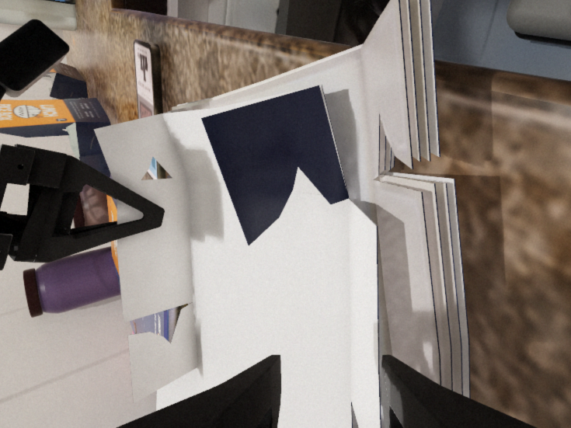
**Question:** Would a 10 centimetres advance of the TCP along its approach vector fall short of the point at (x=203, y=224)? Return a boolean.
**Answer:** True

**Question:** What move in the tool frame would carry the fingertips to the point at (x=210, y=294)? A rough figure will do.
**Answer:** 10 centimetres left, 5 centimetres down, 17 centimetres forward

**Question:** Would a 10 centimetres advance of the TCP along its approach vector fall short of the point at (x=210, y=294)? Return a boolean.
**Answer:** True

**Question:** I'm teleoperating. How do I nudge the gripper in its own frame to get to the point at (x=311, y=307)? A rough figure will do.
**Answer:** 1 centimetre left, 2 centimetres down, 9 centimetres forward

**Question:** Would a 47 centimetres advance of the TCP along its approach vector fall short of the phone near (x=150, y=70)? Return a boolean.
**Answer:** False

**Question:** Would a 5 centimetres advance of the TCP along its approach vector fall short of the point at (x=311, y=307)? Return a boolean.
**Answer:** True

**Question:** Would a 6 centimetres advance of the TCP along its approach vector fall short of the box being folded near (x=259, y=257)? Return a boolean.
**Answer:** True

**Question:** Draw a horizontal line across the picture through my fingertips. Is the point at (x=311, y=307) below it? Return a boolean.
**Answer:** False

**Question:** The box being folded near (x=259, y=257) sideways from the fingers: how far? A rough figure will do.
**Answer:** 5 centimetres left

